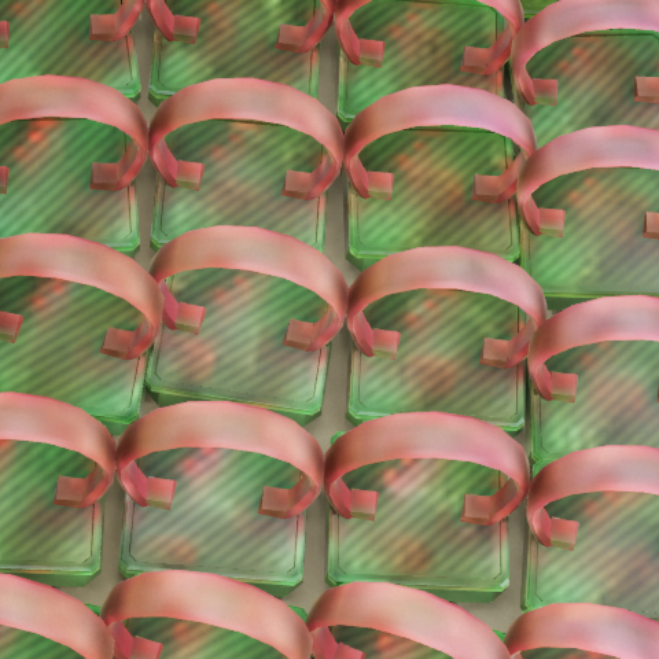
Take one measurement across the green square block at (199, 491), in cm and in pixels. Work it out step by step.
True span ≈ 4.6 cm
Opposite edges: (119, 482), (308, 505)
Span in pixels = √((308 − 119)² + (505 − 482)²) = 190 px
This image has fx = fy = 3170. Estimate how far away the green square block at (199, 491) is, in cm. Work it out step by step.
Distance = focal length × true span / span in pixels = 3170 × 4.6 / 190 = 76.7 cm
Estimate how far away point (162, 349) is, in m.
0.796
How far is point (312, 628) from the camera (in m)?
0.736
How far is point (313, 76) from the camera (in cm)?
84.3
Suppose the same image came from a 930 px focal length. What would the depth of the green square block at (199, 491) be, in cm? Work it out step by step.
Distance = focal length × true span / span in pixels = 930 × 4.6 / 190 = 22.5 cm
